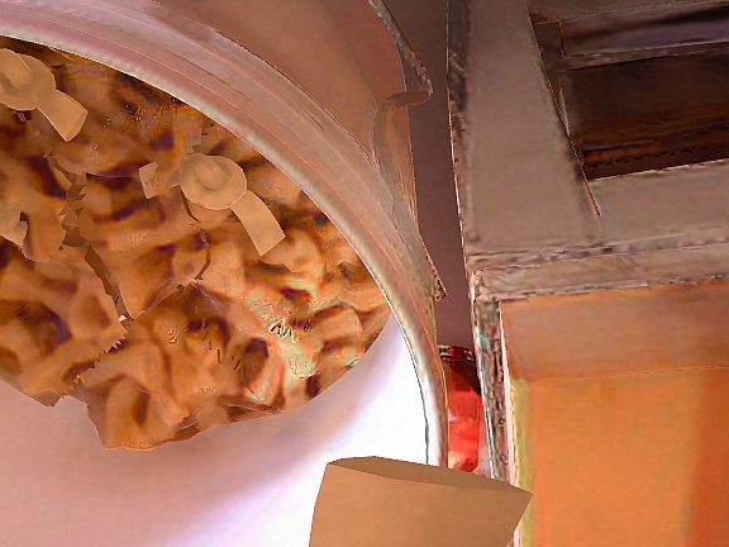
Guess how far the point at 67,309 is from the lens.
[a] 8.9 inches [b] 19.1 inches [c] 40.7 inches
b
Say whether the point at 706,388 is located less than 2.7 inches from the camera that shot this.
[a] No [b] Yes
a
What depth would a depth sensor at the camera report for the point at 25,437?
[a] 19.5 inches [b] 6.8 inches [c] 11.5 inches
a
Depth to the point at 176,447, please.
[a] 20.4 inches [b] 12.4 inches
a
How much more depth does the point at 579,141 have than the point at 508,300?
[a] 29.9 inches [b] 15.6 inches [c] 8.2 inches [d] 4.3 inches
c
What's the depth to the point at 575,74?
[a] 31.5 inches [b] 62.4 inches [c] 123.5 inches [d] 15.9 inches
d
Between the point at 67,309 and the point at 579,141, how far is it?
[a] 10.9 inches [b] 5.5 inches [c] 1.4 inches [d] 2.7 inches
a
